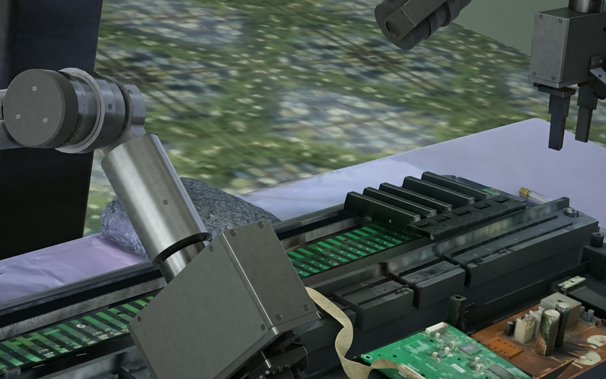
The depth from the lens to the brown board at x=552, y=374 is 1.33m.
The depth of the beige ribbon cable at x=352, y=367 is 1.31m.
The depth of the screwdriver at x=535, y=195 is 1.91m.
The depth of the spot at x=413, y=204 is 1.61m.
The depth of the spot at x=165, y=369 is 1.12m.
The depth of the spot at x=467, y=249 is 1.57m.
